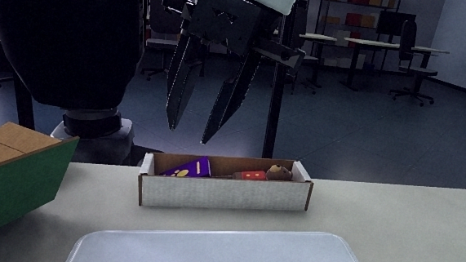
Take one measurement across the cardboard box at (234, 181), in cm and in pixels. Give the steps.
Real span ~ 17.8 cm
Opposite edges: (138, 179), (314, 184)
Span in the image = sqrt((314 - 138)**2 + (184 - 179)**2) = 176 px
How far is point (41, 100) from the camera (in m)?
0.503
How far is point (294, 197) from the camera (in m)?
0.342
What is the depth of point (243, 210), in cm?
33.9
